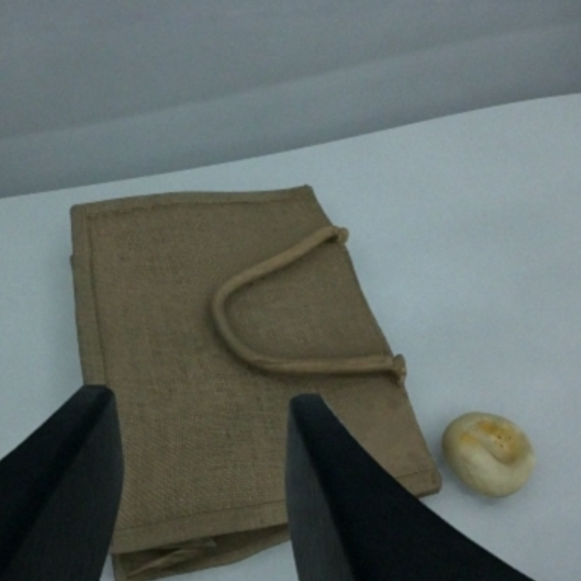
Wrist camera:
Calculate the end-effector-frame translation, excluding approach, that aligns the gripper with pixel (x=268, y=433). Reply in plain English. About 3.2 cm to the right and 20.7 cm down.
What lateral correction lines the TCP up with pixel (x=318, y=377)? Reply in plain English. I'd say 7.7 cm to the right.
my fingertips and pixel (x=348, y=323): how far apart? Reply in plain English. I'd put it at 40.4 cm.
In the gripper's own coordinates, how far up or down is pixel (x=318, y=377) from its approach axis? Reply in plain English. The TCP, moving up or down in gripper coordinates to center on pixel (x=318, y=377), needs to go 18.4 cm down.
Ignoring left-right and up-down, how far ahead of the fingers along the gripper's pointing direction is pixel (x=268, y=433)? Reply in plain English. I'd say 26.6 cm.
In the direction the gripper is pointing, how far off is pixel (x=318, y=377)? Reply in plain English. About 31.4 cm along the axis.
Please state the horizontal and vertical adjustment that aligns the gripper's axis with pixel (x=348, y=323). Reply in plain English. The alignment correction needed for pixel (x=348, y=323) in the gripper's frame is 10.7 cm to the right and 15.4 cm down.
